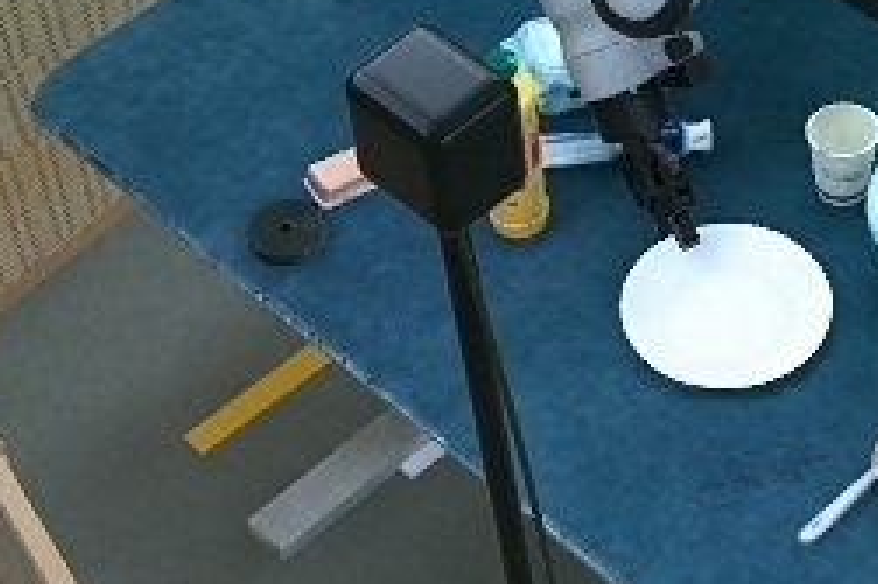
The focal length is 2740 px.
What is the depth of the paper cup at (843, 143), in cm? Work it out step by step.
Actual size ≈ 10.1 cm
Opposite edges: (843, 105), (843, 205)
Size in pixels = 205 - 105 = 100 px
Distance = focal length * actual size / size in pixels = 2740 * 10.1 / 100 = 276.7 cm
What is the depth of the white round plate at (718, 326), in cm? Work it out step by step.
Actual size ≈ 20.9 cm
Opposite edges: (620, 305), (831, 305)
Size in pixels = 831 - 620 = 211 px
Distance = focal length * actual size / size in pixels = 2740 * 20.9 / 211 = 271.4 cm
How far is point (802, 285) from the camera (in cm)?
273.2
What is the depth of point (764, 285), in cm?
275.1
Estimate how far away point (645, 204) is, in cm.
277.0
